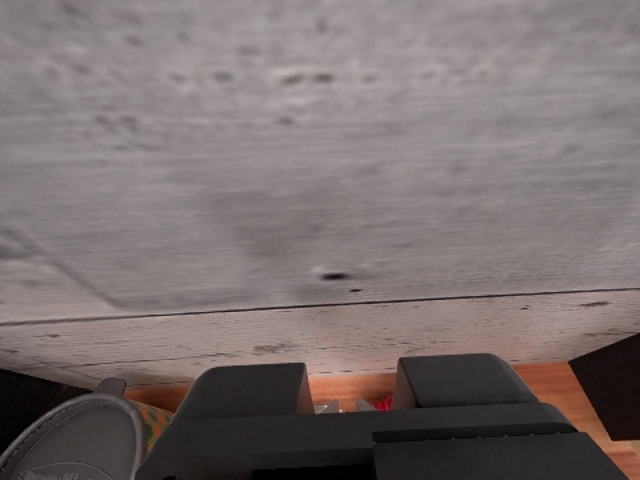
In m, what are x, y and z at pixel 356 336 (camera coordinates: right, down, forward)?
(0.019, 0.047, 0.128)

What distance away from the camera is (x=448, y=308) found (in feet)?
0.343

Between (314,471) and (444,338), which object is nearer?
(314,471)

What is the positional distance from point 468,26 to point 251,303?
3.61 inches

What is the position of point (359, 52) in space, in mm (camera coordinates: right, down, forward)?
(6, -26, 36)

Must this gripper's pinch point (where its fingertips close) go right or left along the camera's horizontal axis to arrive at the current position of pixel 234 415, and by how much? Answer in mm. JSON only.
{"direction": "left", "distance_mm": 28}

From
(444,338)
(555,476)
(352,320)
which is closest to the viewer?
(555,476)

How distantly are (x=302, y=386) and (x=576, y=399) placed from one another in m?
0.237

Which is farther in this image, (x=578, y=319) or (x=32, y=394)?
(x=32, y=394)

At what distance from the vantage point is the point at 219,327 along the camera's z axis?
0.113 metres

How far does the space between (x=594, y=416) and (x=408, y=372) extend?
0.228 meters

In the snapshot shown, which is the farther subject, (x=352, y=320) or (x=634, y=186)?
(x=352, y=320)

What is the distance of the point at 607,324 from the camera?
12.6cm

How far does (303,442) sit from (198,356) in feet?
0.426

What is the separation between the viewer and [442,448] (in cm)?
3.3

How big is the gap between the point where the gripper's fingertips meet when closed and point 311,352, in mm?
34

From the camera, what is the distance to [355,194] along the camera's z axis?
0.056 meters

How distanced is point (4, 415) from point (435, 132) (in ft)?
0.769

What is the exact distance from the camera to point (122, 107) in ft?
0.140

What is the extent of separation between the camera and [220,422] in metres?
0.039

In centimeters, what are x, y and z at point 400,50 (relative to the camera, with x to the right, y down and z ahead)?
(1.1, -2.6, 3.6)

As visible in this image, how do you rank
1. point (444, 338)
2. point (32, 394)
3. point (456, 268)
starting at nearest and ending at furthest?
point (456, 268) < point (444, 338) < point (32, 394)

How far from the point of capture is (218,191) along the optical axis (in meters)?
0.056

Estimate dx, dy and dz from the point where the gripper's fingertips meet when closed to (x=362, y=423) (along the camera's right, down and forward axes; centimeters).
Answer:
(-1.0, -6.4, -10.6)

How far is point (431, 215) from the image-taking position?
6.2 centimetres

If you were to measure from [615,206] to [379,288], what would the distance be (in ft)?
0.212
